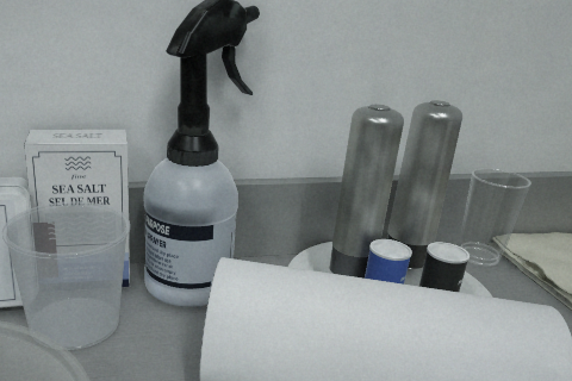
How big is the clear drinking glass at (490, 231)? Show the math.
Physical size ≈ 12.9 cm
Endpoints: (483, 266), (503, 170)
Size in the image = √((503 - 483)² + (266 - 170)²) = 98 px
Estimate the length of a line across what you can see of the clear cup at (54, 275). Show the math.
Physical size ≈ 9.5 cm
Endpoints: (15, 275), (122, 275)
Size in the image = 122 - 15 = 107 px
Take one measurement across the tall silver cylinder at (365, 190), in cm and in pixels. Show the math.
Physical size ≈ 4.9 cm
Endpoints: (340, 186), (389, 194)
Size in the image = √((389 - 340)² + (194 - 186)²) = 50 px
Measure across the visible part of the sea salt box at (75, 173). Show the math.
Physical size ≈ 9.9 cm
Endpoints: (27, 173), (128, 173)
Size in the image = 128 - 27 = 101 px
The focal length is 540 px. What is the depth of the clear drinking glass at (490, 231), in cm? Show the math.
Depth = focal length × physical size / size in the image = 540 × 12.9 / 98 = 71.1 cm
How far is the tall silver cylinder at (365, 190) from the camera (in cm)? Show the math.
Depth = focal length × physical size / size in the image = 540 × 4.9 / 50 = 52.9 cm
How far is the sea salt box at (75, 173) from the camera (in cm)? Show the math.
Depth = focal length × physical size / size in the image = 540 × 9.9 / 101 = 52.9 cm
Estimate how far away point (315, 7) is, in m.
0.598
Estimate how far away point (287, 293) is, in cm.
43.8
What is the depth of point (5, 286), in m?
0.547
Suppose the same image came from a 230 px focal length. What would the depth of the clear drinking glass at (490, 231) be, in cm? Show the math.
Depth = focal length × physical size / size in the image = 230 × 12.9 / 98 = 30.3 cm
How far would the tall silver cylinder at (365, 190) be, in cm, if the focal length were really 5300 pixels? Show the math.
Depth = focal length × physical size / size in the image = 5300 × 4.9 / 50 = 519.4 cm
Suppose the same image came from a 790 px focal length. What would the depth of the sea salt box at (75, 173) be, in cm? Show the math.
Depth = focal length × physical size / size in the image = 790 × 9.9 / 101 = 77.4 cm
